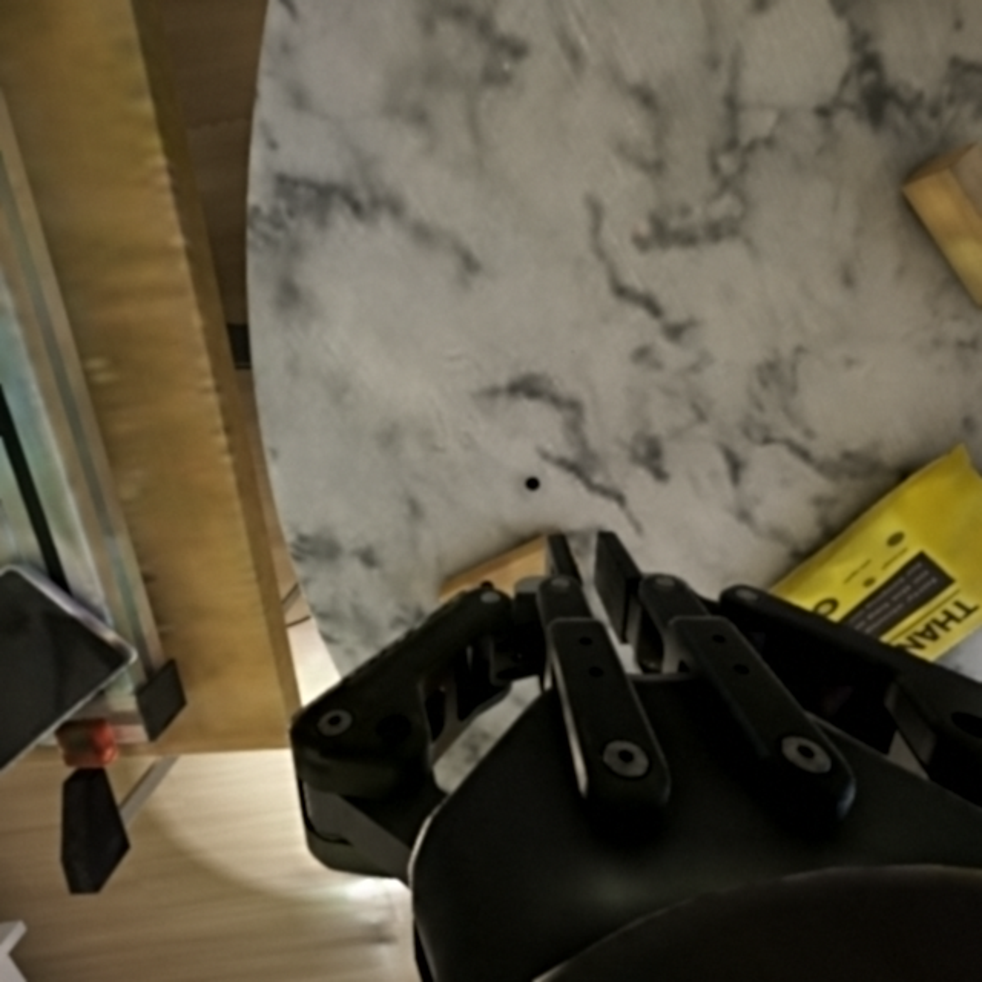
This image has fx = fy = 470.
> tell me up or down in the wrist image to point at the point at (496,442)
up
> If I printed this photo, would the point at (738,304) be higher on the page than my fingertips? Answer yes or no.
yes
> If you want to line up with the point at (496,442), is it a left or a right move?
left
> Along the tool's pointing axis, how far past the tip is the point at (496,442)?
9.1 centimeters
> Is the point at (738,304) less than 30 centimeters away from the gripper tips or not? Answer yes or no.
yes
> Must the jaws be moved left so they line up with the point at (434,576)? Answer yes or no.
yes
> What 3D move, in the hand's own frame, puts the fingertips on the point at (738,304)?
right by 9.0 centimeters / up by 9.1 centimeters / forward by 9.4 centimeters
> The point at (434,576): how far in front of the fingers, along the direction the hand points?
8.9 centimeters
